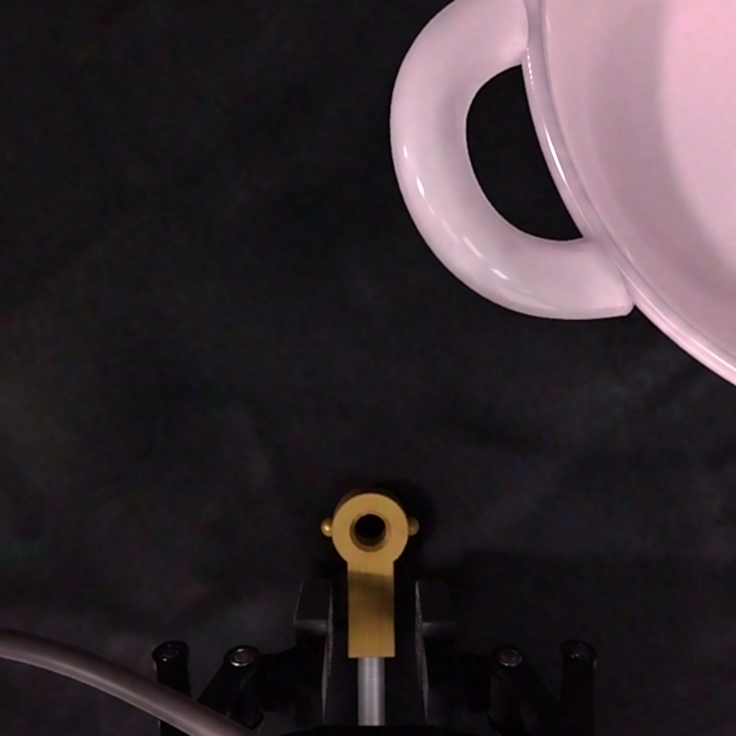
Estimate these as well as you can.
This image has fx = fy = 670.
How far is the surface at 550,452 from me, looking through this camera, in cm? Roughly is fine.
18
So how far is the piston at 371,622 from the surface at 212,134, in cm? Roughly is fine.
13
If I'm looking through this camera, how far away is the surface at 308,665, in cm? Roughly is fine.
14
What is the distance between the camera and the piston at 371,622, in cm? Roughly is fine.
17
